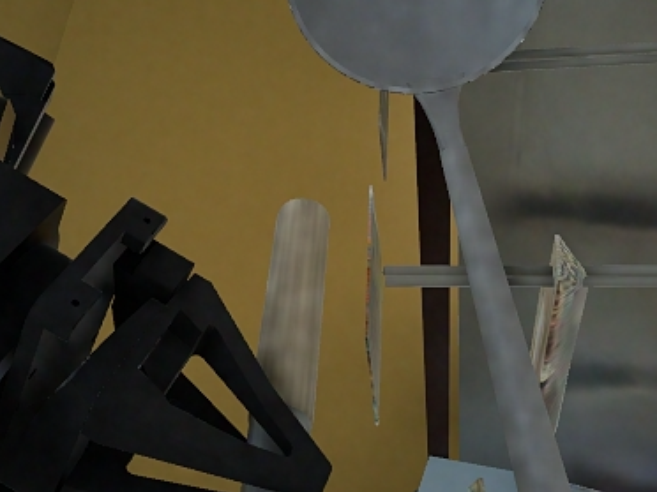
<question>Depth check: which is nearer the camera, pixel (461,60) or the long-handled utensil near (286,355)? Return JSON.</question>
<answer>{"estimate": "long-handled utensil near (286,355)"}</answer>
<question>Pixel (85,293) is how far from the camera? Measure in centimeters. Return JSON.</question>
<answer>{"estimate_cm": 26.7}</answer>
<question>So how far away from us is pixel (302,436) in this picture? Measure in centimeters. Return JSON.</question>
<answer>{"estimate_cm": 31.0}</answer>
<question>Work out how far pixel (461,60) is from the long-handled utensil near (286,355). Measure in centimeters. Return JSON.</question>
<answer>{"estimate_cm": 20.5}</answer>
